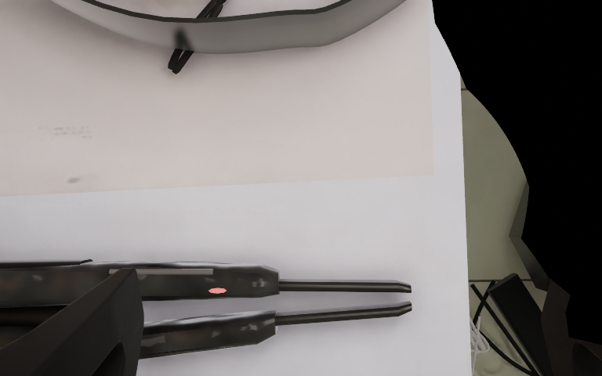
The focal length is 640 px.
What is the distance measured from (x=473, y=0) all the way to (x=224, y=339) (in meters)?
0.272

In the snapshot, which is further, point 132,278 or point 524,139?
point 132,278

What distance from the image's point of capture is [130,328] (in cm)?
12.2

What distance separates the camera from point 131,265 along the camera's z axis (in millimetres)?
282

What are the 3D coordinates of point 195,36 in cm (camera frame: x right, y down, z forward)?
(-4.5, -6.5, 27.7)

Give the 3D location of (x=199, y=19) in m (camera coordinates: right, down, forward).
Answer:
(-0.041, -0.068, 0.258)

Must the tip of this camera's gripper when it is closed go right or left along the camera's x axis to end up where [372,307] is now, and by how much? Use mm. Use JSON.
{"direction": "right", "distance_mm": 23}

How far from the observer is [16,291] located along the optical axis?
0.280m

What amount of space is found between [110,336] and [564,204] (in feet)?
0.338

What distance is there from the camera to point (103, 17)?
11.12 inches

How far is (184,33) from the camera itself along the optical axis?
27.4cm

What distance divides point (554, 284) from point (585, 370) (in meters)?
0.017

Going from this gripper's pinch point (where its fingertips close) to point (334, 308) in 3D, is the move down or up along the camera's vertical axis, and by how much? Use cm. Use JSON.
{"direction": "down", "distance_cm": 3.3}

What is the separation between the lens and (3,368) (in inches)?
3.26

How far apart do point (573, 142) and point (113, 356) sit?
0.371ft

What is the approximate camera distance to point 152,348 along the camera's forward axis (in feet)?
0.913

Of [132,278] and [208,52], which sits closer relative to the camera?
[132,278]

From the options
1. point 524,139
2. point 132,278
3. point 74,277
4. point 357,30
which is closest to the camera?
point 524,139

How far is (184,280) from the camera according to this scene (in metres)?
0.279

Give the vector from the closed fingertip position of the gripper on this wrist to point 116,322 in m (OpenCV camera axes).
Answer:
(-0.041, 0.002, -0.017)

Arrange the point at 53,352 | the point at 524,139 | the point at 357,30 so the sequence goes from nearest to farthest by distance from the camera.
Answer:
the point at 524,139
the point at 53,352
the point at 357,30

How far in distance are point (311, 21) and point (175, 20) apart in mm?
55

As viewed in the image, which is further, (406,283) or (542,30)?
(406,283)

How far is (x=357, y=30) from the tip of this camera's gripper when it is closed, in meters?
0.197

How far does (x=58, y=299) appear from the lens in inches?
11.05

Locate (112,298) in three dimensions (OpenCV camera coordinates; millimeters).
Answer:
(-32, 19, 110)
